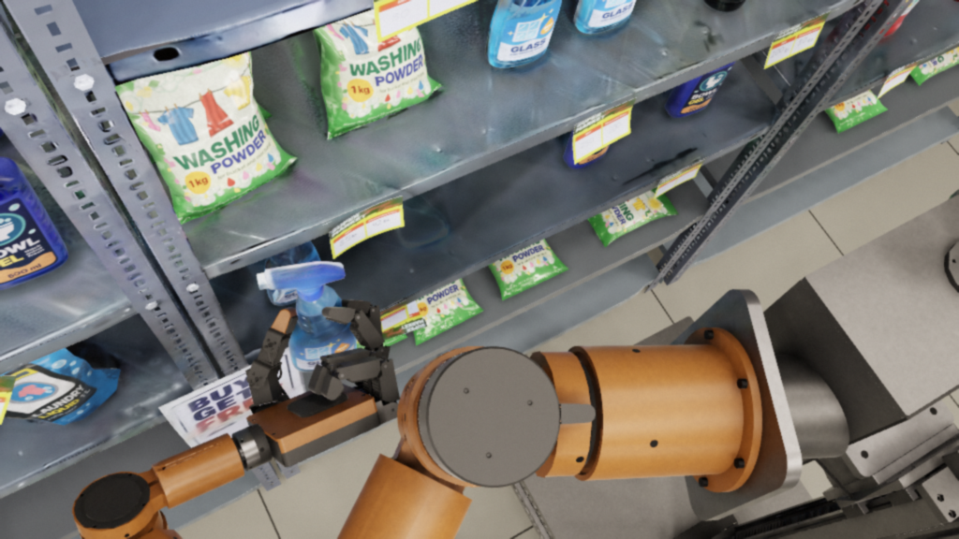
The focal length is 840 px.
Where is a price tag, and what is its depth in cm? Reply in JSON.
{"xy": [383, 215], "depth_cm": 106.8}
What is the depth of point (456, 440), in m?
0.721
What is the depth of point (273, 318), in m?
1.362
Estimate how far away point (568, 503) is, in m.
1.737
